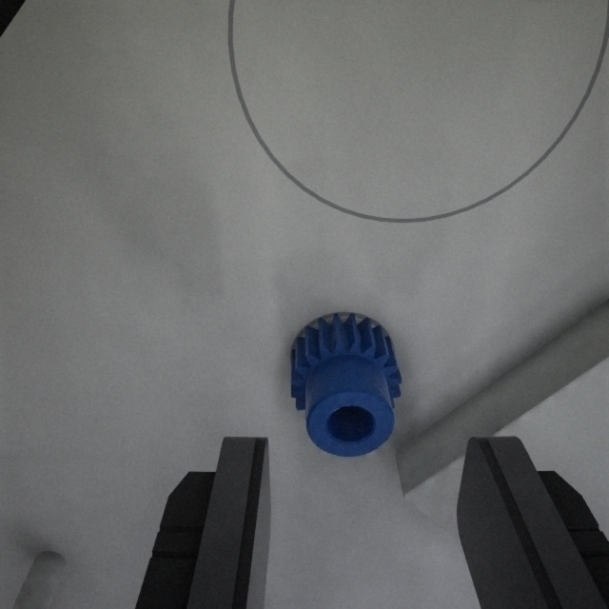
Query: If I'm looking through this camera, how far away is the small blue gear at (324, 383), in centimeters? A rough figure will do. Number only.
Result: 11
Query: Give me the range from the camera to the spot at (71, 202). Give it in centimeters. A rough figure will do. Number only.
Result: 11
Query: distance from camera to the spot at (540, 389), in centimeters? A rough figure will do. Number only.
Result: 12
